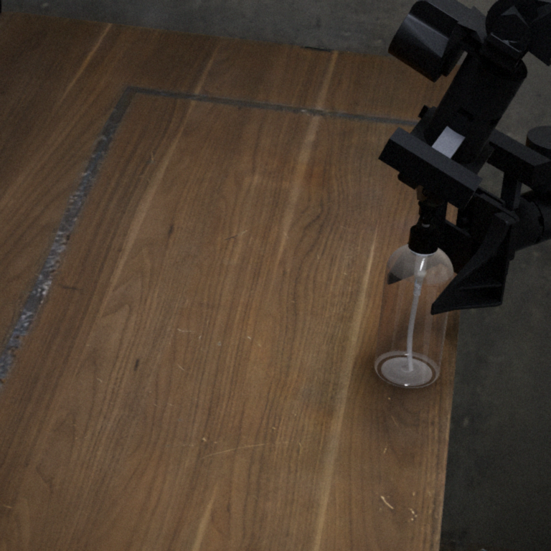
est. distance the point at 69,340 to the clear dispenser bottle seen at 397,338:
0.35 m
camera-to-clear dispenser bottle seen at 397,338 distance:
1.78 m
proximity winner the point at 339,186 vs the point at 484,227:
The point at 484,227
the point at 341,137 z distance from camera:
2.31 m
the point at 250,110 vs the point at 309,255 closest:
The point at 309,255
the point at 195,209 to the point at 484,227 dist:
0.46 m
